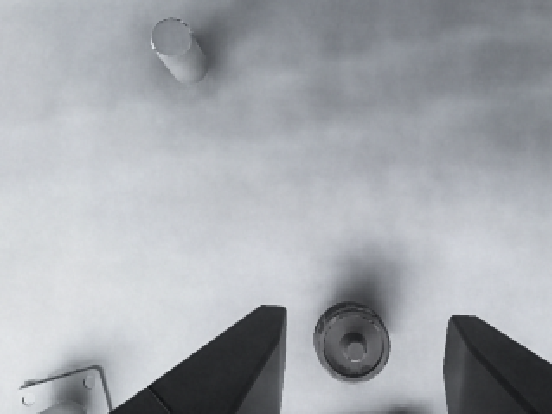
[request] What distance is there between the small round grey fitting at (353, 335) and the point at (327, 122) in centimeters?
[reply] 4.5 centimetres
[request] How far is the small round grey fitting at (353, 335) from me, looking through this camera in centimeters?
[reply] 12.8 centimetres
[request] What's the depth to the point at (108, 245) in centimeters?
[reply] 14.7 centimetres
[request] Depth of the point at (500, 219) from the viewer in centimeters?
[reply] 14.2 centimetres
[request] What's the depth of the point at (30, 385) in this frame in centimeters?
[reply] 14.5 centimetres
